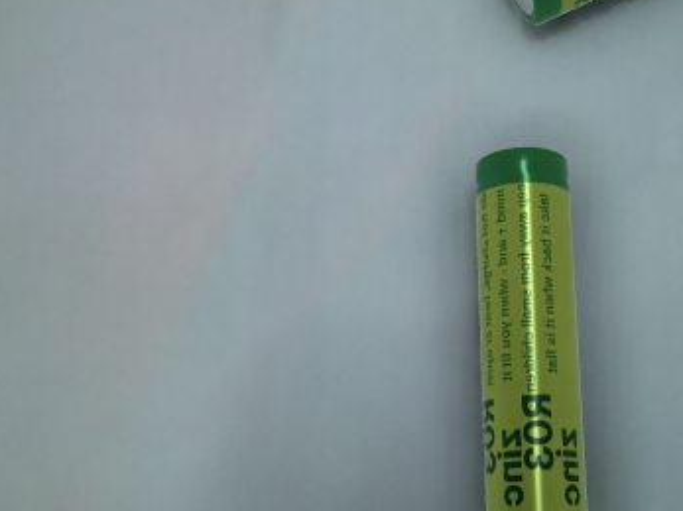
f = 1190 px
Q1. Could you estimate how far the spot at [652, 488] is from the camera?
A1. 12.5 centimeters

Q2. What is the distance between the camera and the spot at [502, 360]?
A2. 12.1 centimeters

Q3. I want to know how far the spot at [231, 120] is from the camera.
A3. 14.0 centimeters

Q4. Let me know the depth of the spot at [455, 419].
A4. 12.9 centimeters

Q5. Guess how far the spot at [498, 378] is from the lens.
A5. 12.1 centimeters

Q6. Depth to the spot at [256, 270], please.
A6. 13.5 centimeters

